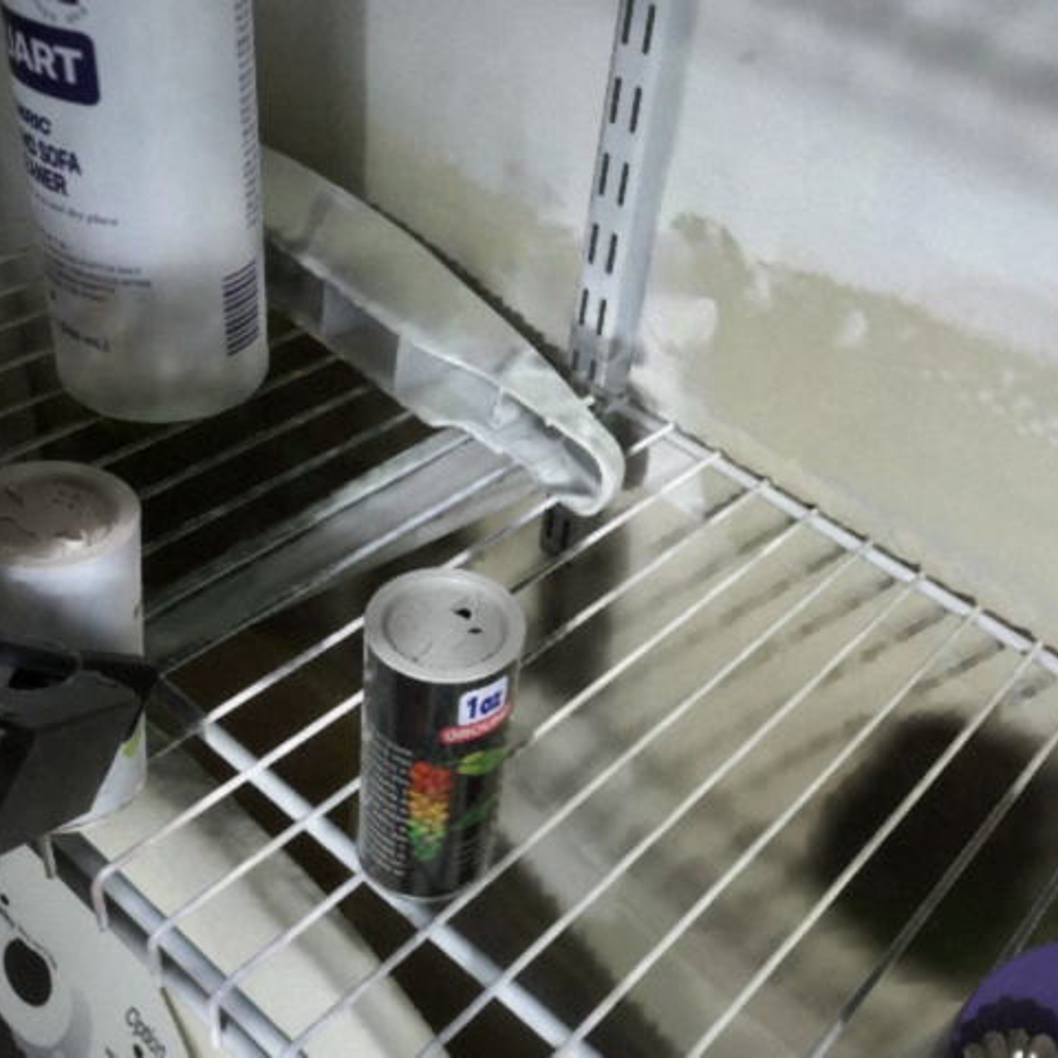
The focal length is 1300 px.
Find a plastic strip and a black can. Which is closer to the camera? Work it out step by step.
Plastic strip: pixel (472, 362), depth ≈ 51.5 cm
Black can: pixel (446, 741), depth ≈ 32.0 cm
Compare the depths: 32.0 < 51.5
Closer to the camera: black can
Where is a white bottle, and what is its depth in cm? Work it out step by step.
Position in the image: (102, 80)
Endpoints: (33, 214), (261, 202)
Size in the image = √((261 - 33)² + (214 - 202)²) = 228 px
Physical size ≈ 7.8 cm
Depth = focal length · physical size / size in the image = 1300 · 7.8 / 228 = 44.5 cm
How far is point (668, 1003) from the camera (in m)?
0.83
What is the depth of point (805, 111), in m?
0.49
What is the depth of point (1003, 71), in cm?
43.5
